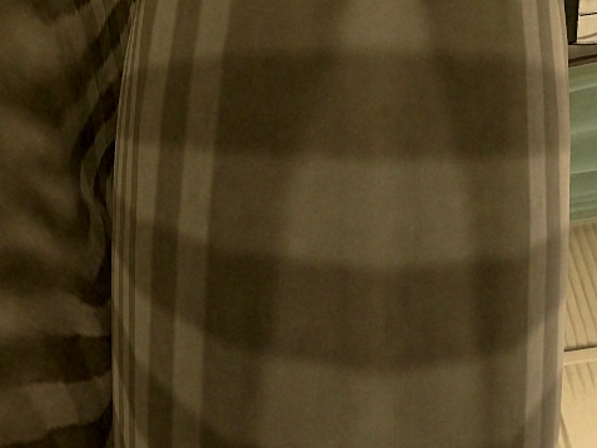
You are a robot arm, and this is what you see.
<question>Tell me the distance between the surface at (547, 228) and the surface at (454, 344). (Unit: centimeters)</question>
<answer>approximately 2.6 centimeters</answer>
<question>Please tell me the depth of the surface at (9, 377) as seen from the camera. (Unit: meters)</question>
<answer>approximately 0.217 meters</answer>
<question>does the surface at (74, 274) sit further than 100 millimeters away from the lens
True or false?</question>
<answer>true</answer>
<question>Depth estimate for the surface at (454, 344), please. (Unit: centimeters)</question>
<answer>approximately 8.3 centimeters</answer>
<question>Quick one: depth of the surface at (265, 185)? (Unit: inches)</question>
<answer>approximately 3.3 inches</answer>
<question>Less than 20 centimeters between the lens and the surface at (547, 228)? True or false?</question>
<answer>true</answer>
